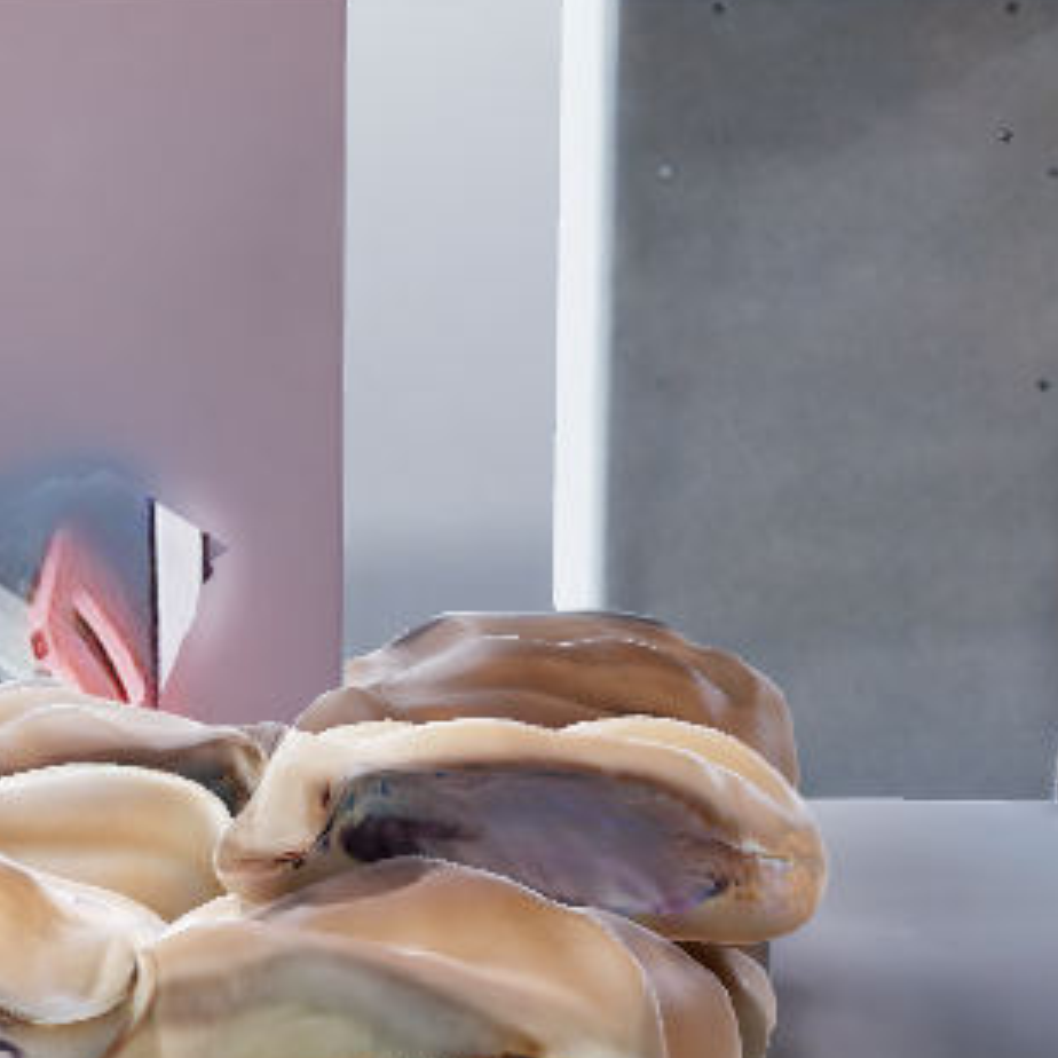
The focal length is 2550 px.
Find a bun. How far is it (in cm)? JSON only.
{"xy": [688, 822], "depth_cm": 49.3}
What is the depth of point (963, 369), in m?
0.914
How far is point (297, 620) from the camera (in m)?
2.047
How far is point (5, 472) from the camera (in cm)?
202.9
